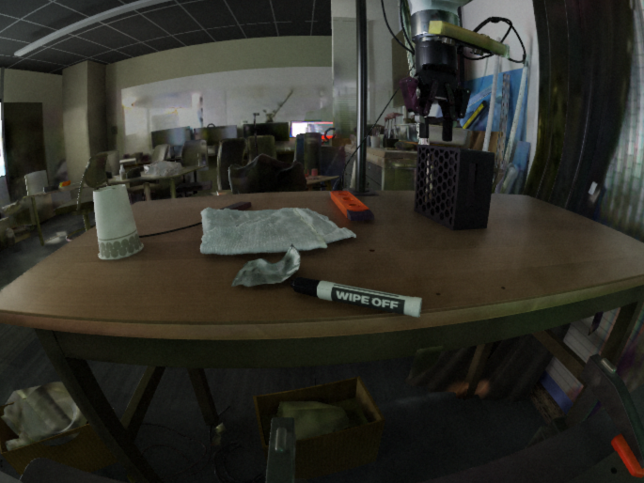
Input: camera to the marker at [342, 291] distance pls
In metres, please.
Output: 0.269 m
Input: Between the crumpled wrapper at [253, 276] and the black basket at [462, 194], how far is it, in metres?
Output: 0.355 m
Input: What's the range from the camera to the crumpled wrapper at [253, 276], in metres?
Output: 0.311 m
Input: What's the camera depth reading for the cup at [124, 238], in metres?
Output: 0.376 m
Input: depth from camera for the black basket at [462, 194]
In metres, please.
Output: 0.469 m
